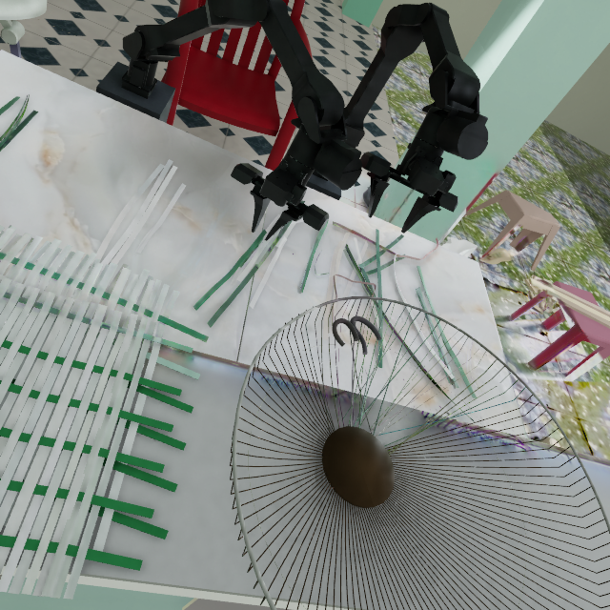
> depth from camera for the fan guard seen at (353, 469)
0.582 m, roughly.
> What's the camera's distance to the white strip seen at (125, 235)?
I'd estimate 0.822 m.
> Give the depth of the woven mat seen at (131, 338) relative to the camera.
Somewhere near 0.574 m.
